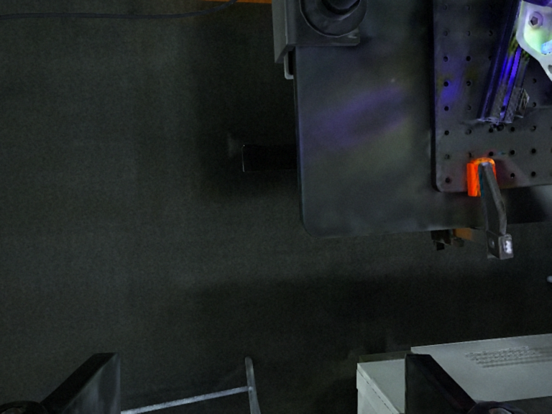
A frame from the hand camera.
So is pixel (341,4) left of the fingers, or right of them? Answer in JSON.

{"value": "right"}

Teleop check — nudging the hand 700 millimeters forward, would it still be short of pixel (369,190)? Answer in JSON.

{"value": false}

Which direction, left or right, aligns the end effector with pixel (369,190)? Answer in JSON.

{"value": "right"}

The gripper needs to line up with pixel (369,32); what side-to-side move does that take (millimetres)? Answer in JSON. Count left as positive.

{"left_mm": -99}

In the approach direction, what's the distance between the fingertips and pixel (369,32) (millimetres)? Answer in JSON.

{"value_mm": 323}

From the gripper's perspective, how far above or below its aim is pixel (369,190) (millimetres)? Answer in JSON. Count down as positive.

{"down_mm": -58}

